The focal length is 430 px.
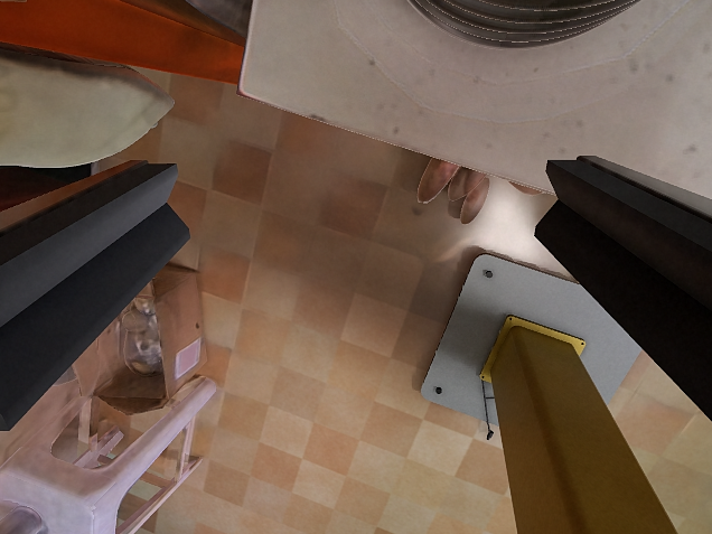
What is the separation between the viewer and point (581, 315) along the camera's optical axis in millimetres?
1043

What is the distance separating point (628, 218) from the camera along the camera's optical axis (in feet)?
0.244

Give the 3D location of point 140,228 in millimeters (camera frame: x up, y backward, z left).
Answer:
(9, -98, 49)

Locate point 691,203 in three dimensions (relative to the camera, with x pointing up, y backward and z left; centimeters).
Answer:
(1.1, -7.2, -5.6)

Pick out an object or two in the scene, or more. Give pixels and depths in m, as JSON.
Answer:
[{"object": "plastic stool", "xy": [21, 481], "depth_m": 0.956}, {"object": "sweet potato", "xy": [433, 183], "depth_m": 0.972}]

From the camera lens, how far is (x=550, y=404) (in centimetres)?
77.4

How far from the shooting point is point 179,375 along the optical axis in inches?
46.78

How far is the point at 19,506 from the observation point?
974 millimetres

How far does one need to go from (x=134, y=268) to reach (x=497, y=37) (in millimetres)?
192

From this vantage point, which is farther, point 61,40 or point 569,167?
point 61,40

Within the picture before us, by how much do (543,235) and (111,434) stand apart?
1.713 metres

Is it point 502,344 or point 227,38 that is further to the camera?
point 502,344

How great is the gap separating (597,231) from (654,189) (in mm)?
15

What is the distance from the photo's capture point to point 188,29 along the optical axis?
1.022ft

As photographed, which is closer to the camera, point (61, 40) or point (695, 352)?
point (695, 352)

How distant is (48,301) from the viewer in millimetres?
69

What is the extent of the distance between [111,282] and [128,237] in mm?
14

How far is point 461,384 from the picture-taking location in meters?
1.164
